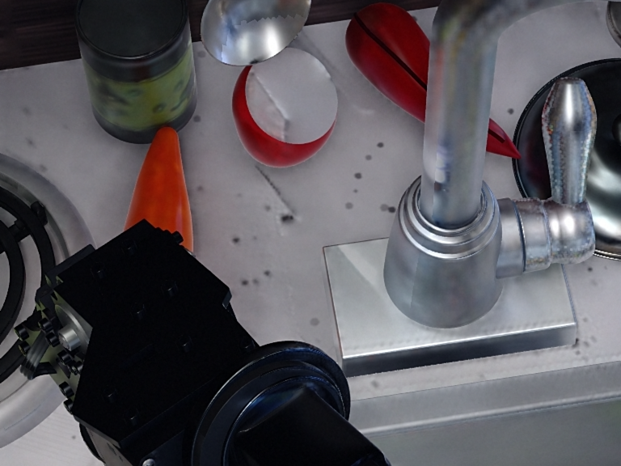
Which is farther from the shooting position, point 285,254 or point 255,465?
point 285,254

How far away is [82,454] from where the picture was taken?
855mm

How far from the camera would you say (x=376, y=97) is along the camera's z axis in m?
0.926

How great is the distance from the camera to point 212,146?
91.7 cm

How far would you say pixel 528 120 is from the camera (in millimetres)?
914

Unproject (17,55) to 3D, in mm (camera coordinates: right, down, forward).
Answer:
(-121, -74, 928)

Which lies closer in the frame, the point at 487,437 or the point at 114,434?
the point at 114,434

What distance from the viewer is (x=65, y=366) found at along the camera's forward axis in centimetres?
66.2

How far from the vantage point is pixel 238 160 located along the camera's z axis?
35.96 inches

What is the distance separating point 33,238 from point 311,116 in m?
0.120

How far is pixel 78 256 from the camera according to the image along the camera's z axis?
0.677 metres

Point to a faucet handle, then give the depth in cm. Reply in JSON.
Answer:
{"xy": [567, 151], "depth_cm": 83.3}

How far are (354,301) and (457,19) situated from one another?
19.3cm

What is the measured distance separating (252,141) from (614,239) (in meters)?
0.148

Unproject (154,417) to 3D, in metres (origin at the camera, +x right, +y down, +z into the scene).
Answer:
(-0.040, 0.047, 0.574)

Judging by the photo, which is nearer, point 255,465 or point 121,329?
point 255,465

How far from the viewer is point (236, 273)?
890 millimetres

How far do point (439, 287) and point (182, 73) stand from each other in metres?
0.141
